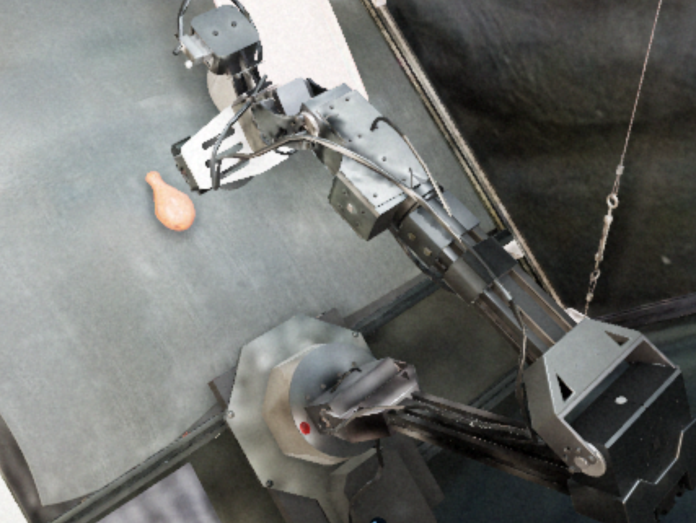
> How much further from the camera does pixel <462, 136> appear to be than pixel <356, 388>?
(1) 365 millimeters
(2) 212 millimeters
1
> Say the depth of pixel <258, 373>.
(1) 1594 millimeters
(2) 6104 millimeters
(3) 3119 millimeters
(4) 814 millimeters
4
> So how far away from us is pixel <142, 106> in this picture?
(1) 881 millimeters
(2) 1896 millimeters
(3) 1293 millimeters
1
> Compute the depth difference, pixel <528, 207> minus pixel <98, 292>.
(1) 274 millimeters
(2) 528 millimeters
1
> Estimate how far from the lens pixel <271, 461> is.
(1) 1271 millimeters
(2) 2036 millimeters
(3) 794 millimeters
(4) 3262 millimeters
3
